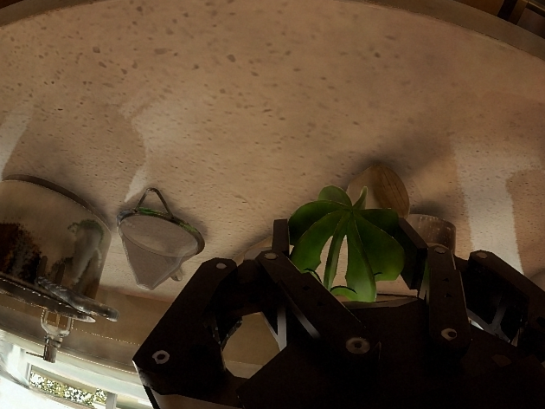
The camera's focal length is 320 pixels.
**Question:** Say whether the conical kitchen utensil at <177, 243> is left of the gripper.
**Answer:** yep

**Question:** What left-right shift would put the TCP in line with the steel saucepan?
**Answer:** 9.0 inches to the left

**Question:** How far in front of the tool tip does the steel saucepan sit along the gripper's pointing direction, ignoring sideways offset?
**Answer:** about 3.0 inches

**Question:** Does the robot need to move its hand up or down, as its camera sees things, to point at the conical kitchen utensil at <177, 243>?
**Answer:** down

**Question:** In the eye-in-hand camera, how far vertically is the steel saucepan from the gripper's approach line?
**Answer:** 1.9 inches down

